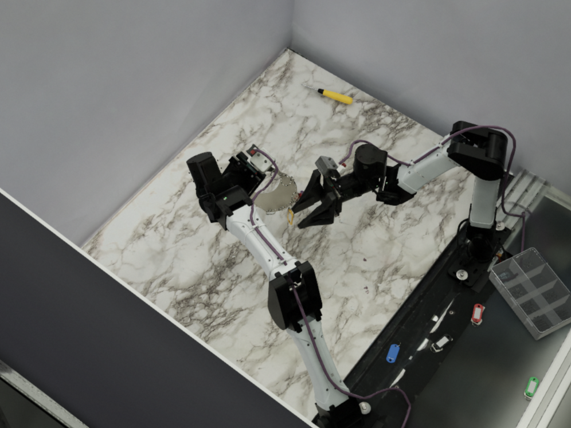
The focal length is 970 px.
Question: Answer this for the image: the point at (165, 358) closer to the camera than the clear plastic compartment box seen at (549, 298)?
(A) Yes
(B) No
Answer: (A)

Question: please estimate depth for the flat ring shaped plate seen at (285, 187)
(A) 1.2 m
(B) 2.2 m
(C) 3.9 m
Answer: (B)

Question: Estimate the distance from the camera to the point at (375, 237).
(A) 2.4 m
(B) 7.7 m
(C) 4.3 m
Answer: (A)

